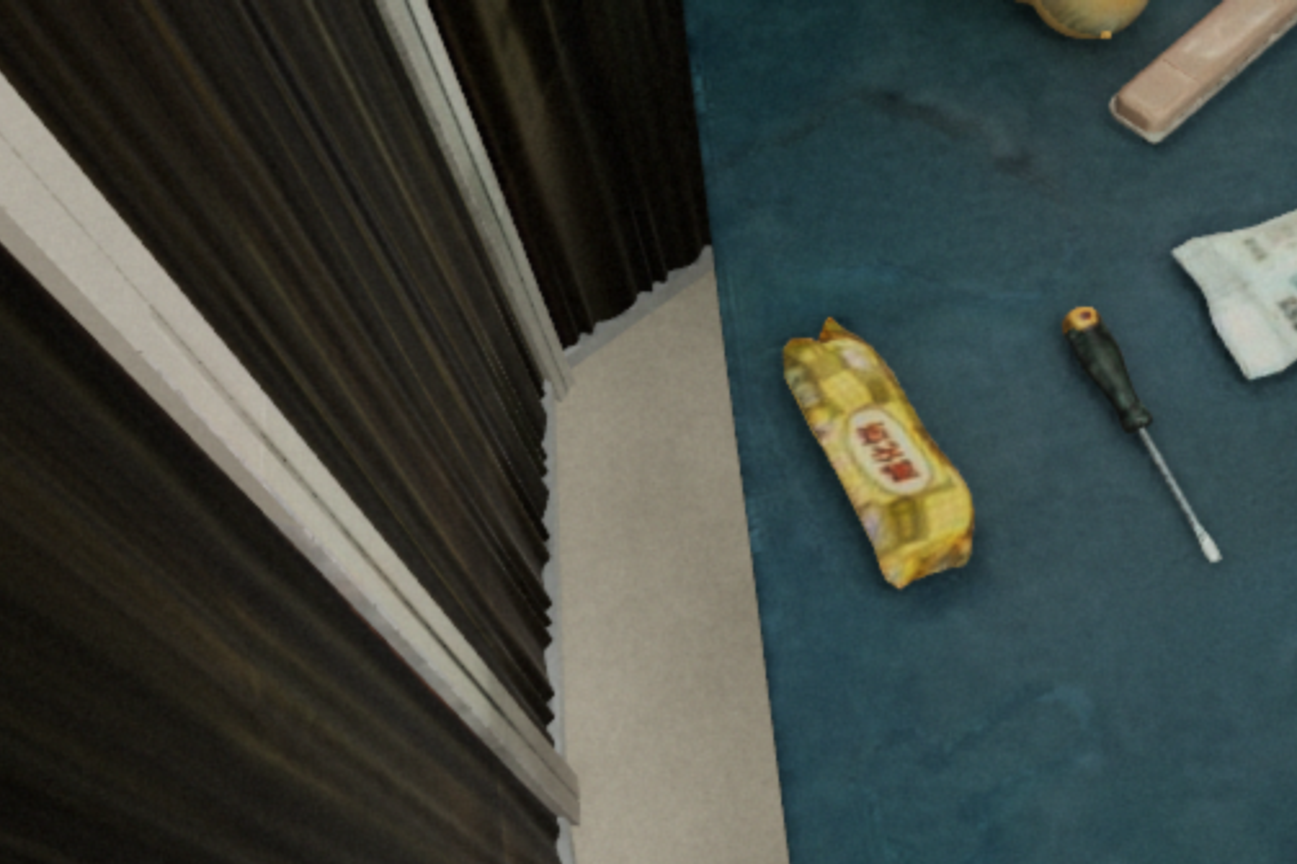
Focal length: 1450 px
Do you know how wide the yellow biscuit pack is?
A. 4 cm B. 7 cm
B.
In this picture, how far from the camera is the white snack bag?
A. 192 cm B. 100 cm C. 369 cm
B.
